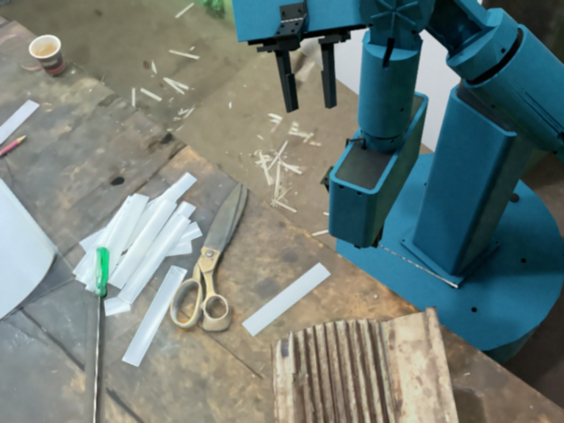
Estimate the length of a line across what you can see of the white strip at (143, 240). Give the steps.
Real size ≈ 14.4 cm
Edge pixels: (114, 285), (170, 201)
Apparent size = sqrt((170 - 114)^2 + (285 - 201)^2) = 101 px
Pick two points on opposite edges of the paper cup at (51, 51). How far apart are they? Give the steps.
Real size ≈ 4.7 cm
Edge pixels: (38, 62), (60, 45)
Apparent size = sqrt((60 - 38)^2 + (62 - 45)^2) = 28 px
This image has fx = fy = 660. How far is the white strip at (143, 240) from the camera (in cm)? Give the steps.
Depth = focal length * real size / apparent size = 660 * 14.4 / 101 = 94.1 cm
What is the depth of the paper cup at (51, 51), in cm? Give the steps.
Depth = focal length * real size / apparent size = 660 * 4.7 / 28 = 110.8 cm
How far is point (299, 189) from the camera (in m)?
2.08
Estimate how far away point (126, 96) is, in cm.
251.6
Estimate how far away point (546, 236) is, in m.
1.64
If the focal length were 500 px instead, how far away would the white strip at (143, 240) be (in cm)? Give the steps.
Depth = focal length * real size / apparent size = 500 * 14.4 / 101 = 71.3 cm
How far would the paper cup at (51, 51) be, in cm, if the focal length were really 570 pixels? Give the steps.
Depth = focal length * real size / apparent size = 570 * 4.7 / 28 = 95.7 cm
